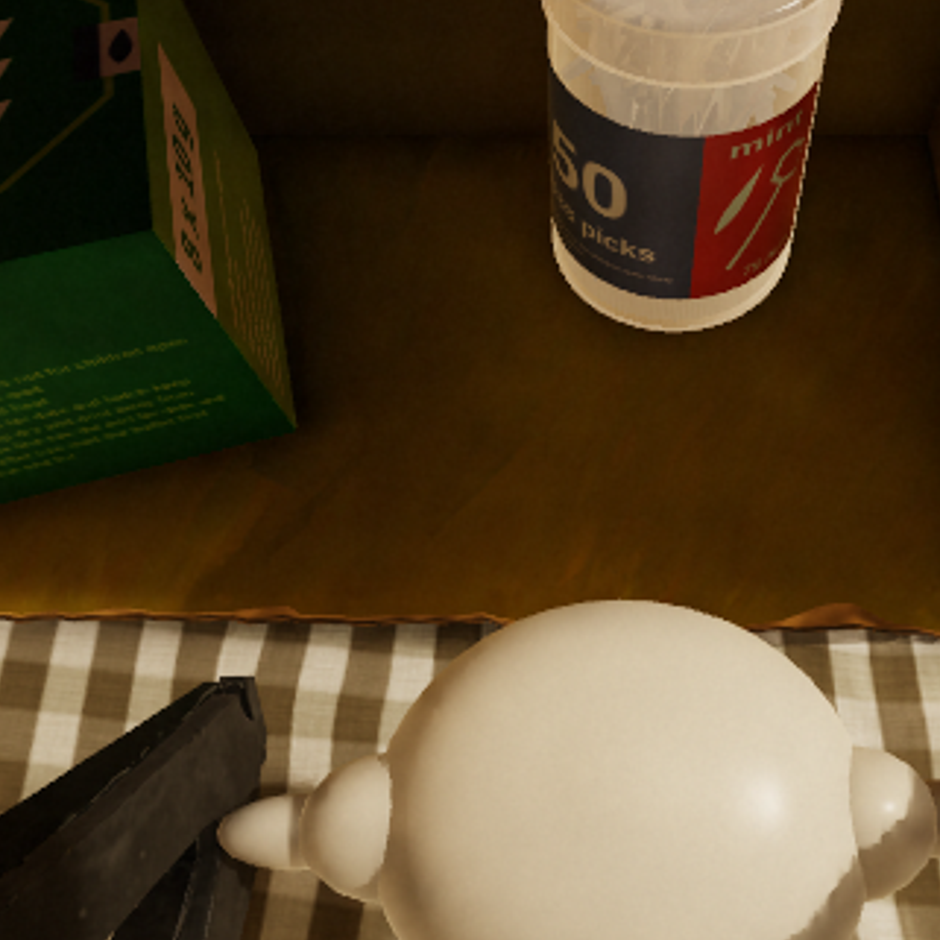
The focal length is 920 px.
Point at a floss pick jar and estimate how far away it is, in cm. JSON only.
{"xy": [642, 51], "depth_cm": 16.2}
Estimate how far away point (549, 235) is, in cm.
24.9
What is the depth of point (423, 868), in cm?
7.5
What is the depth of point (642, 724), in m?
0.076
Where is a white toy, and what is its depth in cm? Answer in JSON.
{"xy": [701, 774], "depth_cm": 7.4}
